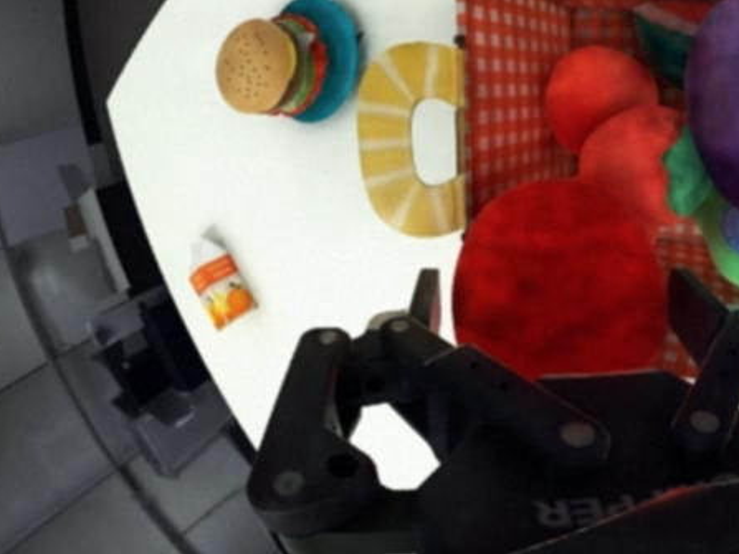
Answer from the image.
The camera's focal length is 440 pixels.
Which sits further from the lens, the toy burger at pixel column 262, row 76 or the point at column 681, row 278? the toy burger at pixel column 262, row 76
Can you estimate how far the toy burger at pixel column 262, row 76 is from the toy juice carton at pixel column 219, row 301, in meters? 0.254 m
The point at column 518, row 90 vs the toy juice carton at pixel column 219, row 301: is the first one nearer the camera? Return a boolean. true
What distance is the point at column 407, row 429 from the camera at, in meters? 0.409 m
camera to the point at column 141, row 121 distance pls
Use meters. 0.512 m
